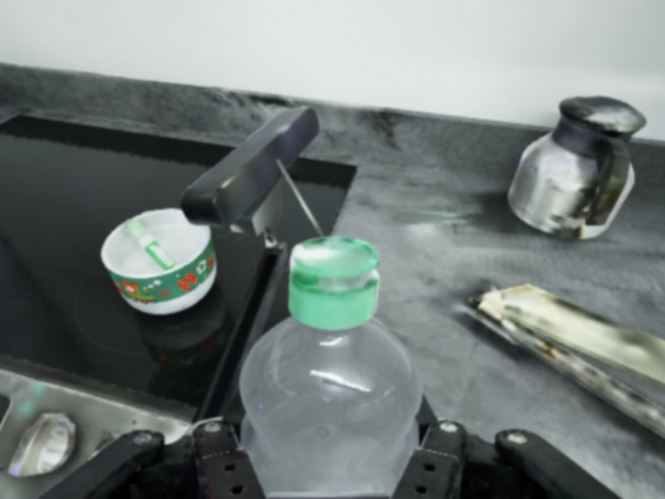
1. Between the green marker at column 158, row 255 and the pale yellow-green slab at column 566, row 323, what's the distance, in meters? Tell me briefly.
About 0.503 meters.
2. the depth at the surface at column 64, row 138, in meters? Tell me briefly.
Maybe 0.837 meters.
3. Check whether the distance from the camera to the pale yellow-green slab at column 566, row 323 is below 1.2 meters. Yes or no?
Yes.
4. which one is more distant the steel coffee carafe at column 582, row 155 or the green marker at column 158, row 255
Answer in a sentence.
The steel coffee carafe sits farther back.
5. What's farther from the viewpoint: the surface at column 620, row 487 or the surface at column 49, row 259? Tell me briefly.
The surface at column 49, row 259, by depth.
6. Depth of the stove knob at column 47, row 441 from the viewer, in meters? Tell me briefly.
Looks like 0.401 meters.
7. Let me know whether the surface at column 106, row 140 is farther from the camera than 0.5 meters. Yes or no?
Yes.
